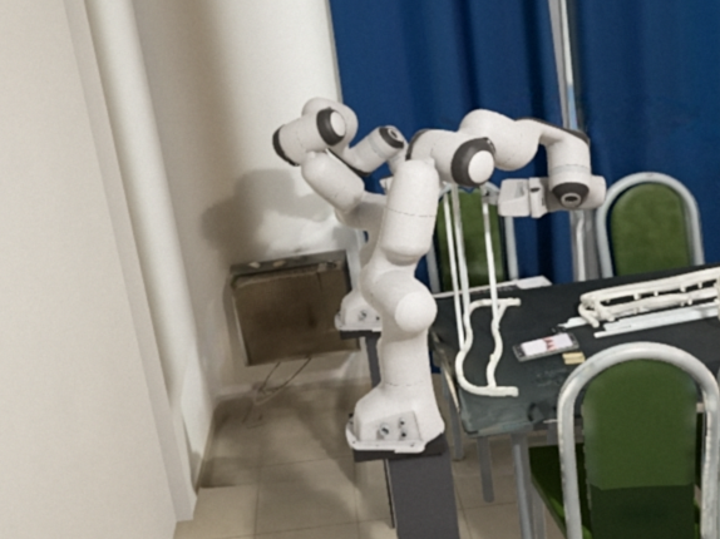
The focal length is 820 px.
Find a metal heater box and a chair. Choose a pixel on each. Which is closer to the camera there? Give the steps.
Metal heater box: at (285, 307), depth ~ 311.9 cm
Chair: at (656, 223), depth ~ 274.3 cm
Depths: 274.3 < 311.9
Answer: chair
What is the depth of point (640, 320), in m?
2.222
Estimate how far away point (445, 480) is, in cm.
185.0
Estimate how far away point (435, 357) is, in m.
2.763
